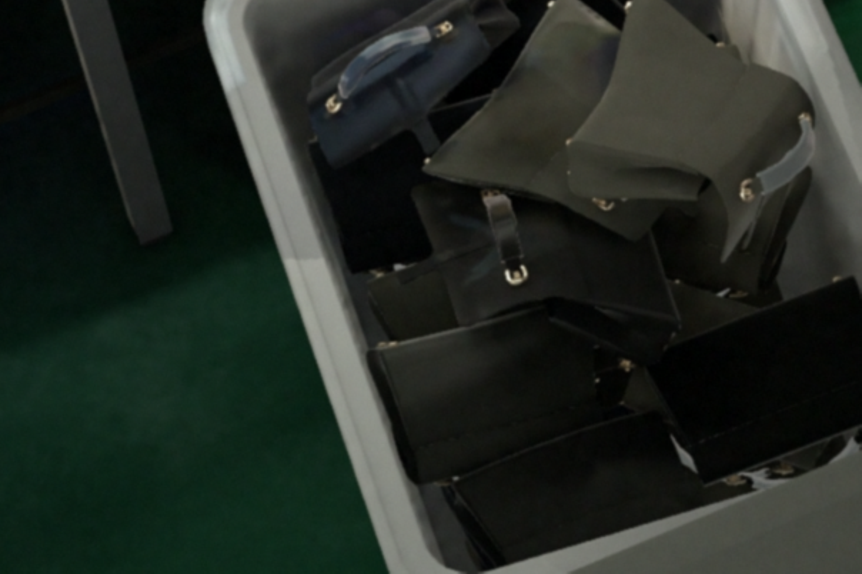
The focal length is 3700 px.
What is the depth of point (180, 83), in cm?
474.2
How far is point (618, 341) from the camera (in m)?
3.930
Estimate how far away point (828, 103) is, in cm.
395.1
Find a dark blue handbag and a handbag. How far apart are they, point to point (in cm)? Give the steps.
Dark blue handbag: pixel (351, 92), depth ≈ 407.1 cm
Handbag: pixel (588, 284), depth ≈ 391.2 cm
Gap across the image ≈ 32.6 cm
Depth gap = 407.1 - 391.2 = 15.9 cm
Straight-line distance = sqrt(gap across the image^2 + depth gap^2) = sqrt(32.6^2 + 15.9^2) = 36.3 cm
